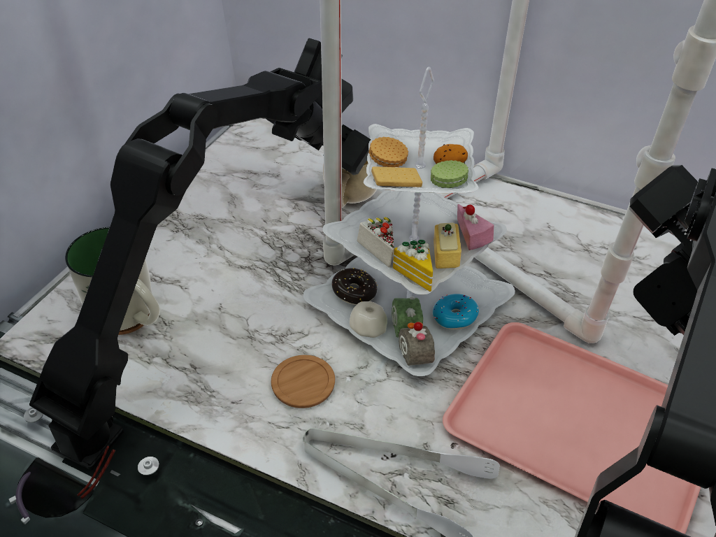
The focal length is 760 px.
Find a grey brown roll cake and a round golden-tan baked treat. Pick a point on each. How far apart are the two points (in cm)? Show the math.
Grey brown roll cake: pixel (414, 350), depth: about 101.4 cm
Round golden-tan baked treat: pixel (380, 147), depth: about 96.7 cm
Difference in the image plane: about 26.9 cm
Depth difference = 101.4 - 96.7 = 4.7 cm
Straight-line distance = sqrt(difference in the image plane^2 + depth difference^2) = sqrt(26.9^2 + 4.7^2) = 27.3 cm
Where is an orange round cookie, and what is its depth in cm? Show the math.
Pixel: (439, 154)
Edge pixels: (433, 154), (467, 152)
Span in pixels = sqrt((467 - 433)^2 + (154 - 152)^2) = 34 px
Real span: about 4.3 cm
Distance from the camera = focal length * real span / span in pixels = 760 * 4.3 / 34 = 96.1 cm
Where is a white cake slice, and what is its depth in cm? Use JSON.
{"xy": [372, 239], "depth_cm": 101.2}
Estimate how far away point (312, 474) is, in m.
0.935
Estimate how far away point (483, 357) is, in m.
1.055
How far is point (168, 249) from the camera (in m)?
1.232
